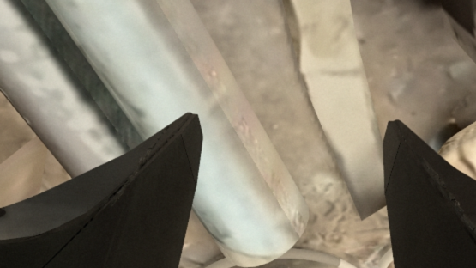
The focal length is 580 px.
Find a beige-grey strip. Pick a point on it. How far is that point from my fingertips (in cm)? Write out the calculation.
Where the fingertips would meet: at (290, 111), depth ≈ 14.3 cm
Beige-grey strip: at (319, 27), depth ≈ 25.8 cm
Ahead = object depth - fingertip depth = 25.8 - 14.3 = 11.5 cm
Right of the fingertips ≈ 1.6 cm
Down from the fingertips ≈ -2.9 cm
Total distance = √(ahead² + right² + down²) = √(11.5² + 1.6² + (-2.9)²) = 12.0 cm
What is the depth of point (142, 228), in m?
0.10
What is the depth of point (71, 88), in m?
0.23
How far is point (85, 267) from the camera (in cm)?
8.0
